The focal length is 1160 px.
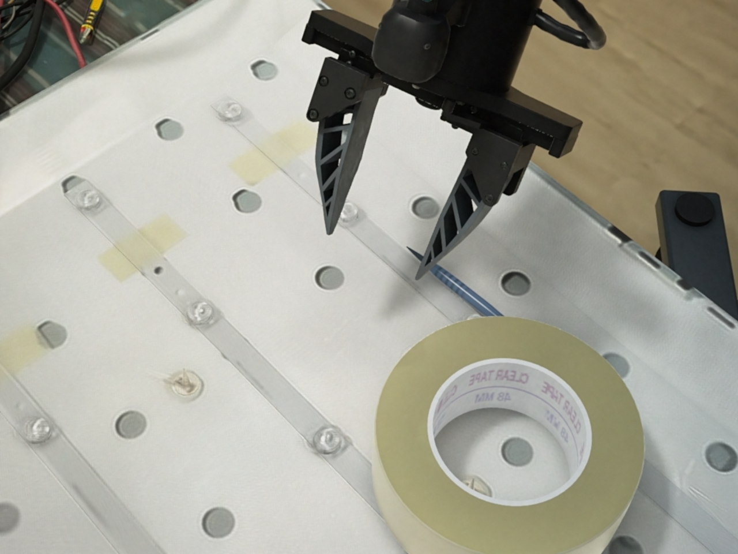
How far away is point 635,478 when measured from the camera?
556 mm

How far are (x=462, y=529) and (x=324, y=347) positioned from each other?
6.03 inches

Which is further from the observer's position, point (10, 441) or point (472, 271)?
point (472, 271)

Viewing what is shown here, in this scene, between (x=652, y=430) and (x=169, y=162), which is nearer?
(x=652, y=430)

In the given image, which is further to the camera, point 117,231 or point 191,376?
point 117,231

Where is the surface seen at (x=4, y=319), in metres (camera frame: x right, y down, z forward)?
(-0.207, 0.024, 0.658)

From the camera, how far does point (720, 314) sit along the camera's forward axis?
648 millimetres

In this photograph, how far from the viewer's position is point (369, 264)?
26.96 inches

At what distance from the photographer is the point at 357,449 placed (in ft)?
2.022

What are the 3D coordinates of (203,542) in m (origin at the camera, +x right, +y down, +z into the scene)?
(-0.084, 0.134, 0.585)

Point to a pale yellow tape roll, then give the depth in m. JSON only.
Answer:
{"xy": [456, 363], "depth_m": 0.590}

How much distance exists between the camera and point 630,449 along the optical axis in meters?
0.565

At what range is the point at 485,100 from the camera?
1.743 ft

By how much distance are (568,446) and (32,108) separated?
0.390m

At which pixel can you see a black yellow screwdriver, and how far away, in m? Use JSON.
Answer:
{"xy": [92, 11], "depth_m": 0.809}

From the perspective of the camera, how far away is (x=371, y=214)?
0.707 m

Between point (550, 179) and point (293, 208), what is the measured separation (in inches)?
6.21

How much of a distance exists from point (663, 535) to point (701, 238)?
3.665 feet

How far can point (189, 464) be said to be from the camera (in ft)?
2.002
